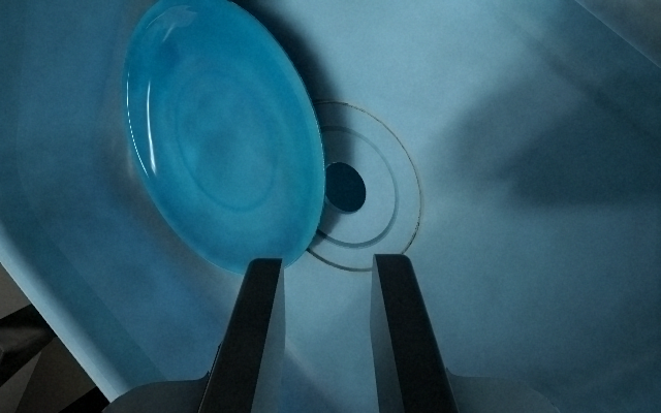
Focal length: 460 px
Q: Would you say the blue plate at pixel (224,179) is less than 2 inches from the gripper's fingertips? Yes or no?
A: no
Q: Quick check: fingertips to the spot at pixel (107,93), along the approach axis, how far?
A: 4.4 inches
Q: Along the line the hand is pointing, how far ahead of the fingertips does the spot at pixel (371,232) lie?
A: 2.5 inches
Q: lateral delta fingertips to the spot at pixel (371,232)
A: right 0.5 inches
Q: hand lined up w/ the spot at pixel (107,93) to within 2 inches? Yes or no?
A: no
